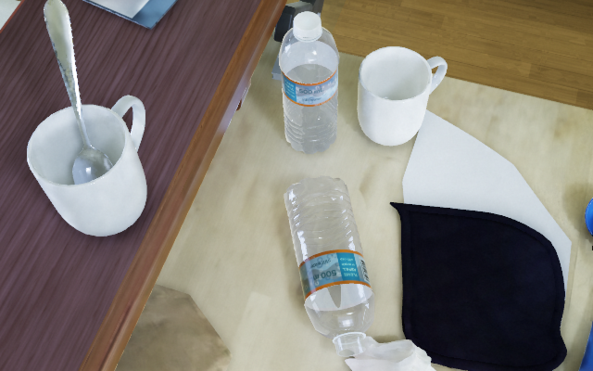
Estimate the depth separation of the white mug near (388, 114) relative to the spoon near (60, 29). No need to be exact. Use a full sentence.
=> In this image, the white mug near (388, 114) is behind the spoon near (60, 29) by roughly 10 inches.
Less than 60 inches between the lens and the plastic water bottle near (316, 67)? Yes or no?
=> yes
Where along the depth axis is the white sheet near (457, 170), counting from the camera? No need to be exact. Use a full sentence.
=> The camera is separated from the white sheet near (457, 170) by 34 inches.
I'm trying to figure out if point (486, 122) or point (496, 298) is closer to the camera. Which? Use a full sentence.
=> When point (486, 122) and point (496, 298) are compared by distance to the camera, the closer is point (496, 298).
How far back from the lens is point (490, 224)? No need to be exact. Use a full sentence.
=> Point (490, 224) sits 32 inches from the camera.
